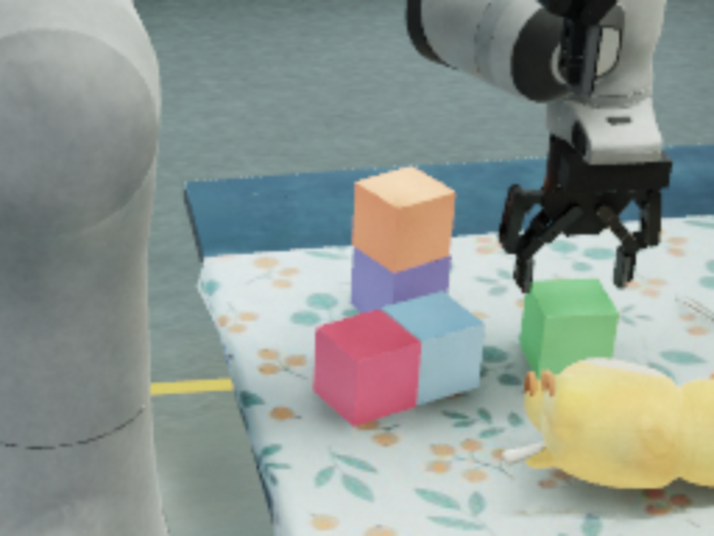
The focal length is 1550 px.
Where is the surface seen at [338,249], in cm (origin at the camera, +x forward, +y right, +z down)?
(172.3, -2.0, -2.0)

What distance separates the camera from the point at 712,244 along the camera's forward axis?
1.772 m

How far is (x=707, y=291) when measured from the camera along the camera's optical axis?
167.4 cm

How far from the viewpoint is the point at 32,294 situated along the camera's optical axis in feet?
2.374

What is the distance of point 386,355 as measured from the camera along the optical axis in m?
1.400

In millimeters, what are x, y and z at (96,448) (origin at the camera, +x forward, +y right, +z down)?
(789, -134, 92)

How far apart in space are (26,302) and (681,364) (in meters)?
0.943

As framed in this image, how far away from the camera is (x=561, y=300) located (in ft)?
4.913

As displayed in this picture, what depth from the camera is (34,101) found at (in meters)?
0.617

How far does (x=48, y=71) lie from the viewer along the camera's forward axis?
618mm

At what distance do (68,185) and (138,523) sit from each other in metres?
0.262

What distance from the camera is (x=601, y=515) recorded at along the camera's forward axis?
1.317m
